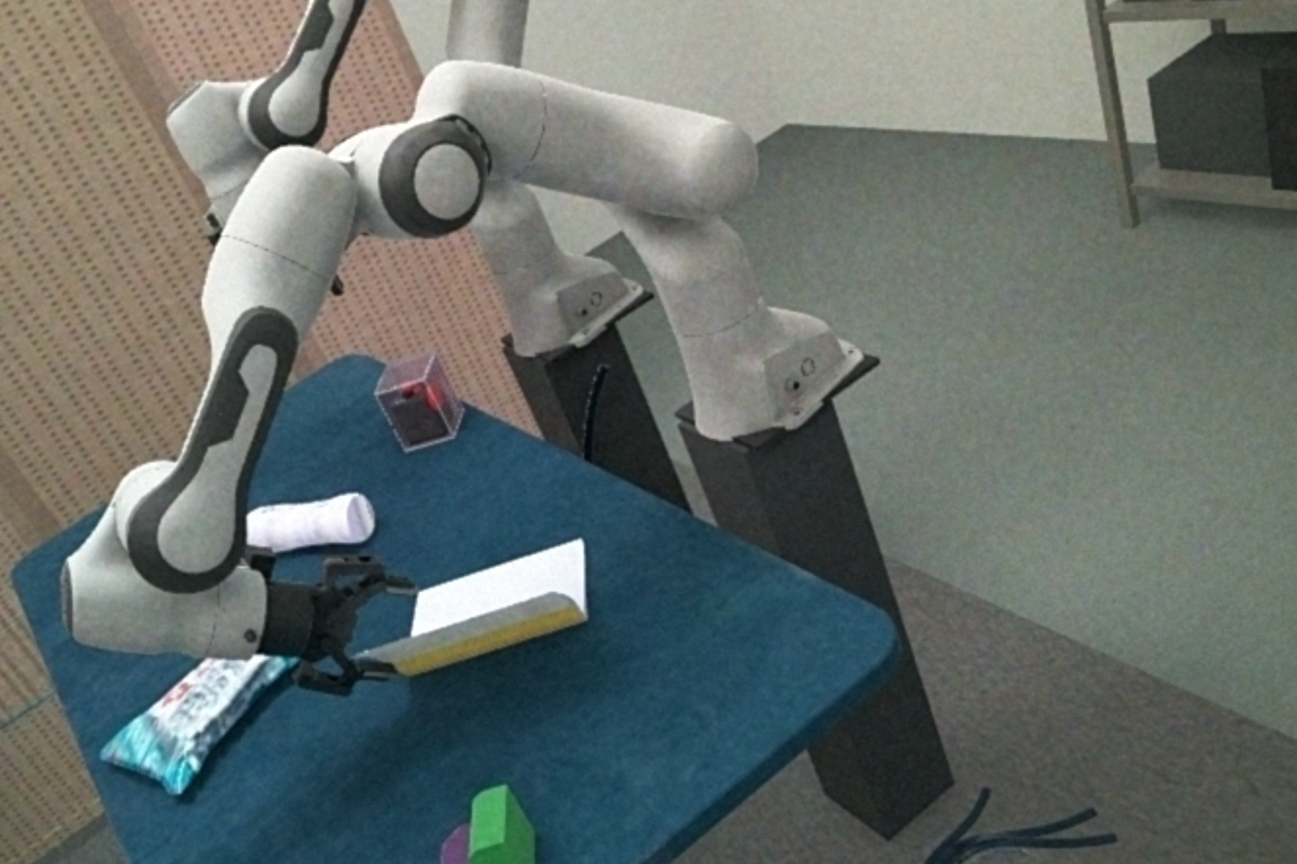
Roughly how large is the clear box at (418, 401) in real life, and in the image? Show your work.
True span ≈ 13.7 cm
Edge pixels: (398, 360), (439, 442)
Span in pixels = √((439 − 398)² + (442 − 360)²) = 92 px
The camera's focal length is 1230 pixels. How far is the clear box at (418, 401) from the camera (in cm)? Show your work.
Depth = focal length × true span / span in pixels = 1230 × 13.7 / 92 = 183.2 cm
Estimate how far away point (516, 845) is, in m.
1.03
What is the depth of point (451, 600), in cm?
143.8
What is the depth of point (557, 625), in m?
1.31
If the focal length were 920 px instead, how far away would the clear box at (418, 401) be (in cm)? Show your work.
Depth = focal length × true span / span in pixels = 920 × 13.7 / 92 = 137.0 cm
